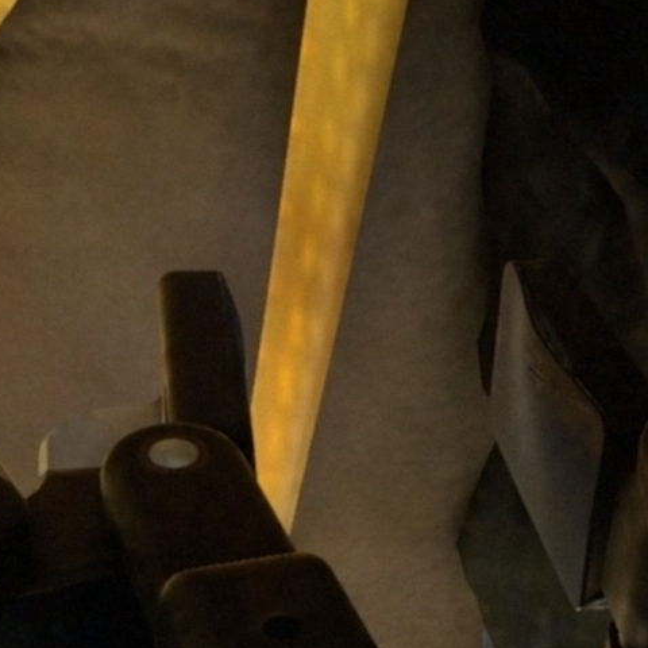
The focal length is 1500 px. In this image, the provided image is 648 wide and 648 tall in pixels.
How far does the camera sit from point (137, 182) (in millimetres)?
200

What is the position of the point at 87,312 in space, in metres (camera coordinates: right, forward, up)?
(-0.035, 0.221, 0.002)

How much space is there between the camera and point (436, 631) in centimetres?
29.7

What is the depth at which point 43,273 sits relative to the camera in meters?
0.216

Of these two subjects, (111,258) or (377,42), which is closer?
(377,42)

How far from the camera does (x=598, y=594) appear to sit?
145 millimetres

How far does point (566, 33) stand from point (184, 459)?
0.289ft

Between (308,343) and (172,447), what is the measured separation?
0.190 feet

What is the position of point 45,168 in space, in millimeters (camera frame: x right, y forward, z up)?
(-37, 200, 21)

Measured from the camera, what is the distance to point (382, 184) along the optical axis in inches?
8.13

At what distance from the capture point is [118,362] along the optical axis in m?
0.230

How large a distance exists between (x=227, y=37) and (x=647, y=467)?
83 mm

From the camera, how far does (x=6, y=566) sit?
4.46 inches

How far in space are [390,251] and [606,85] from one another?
4.4 centimetres

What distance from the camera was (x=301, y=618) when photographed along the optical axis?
9.7 cm

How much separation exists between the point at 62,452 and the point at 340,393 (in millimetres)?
105

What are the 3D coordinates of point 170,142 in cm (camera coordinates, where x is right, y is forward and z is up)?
(-2.0, 19.5, 2.3)

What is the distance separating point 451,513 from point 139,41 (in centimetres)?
11.7

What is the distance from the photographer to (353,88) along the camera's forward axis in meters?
0.142

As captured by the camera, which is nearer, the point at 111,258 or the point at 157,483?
the point at 157,483
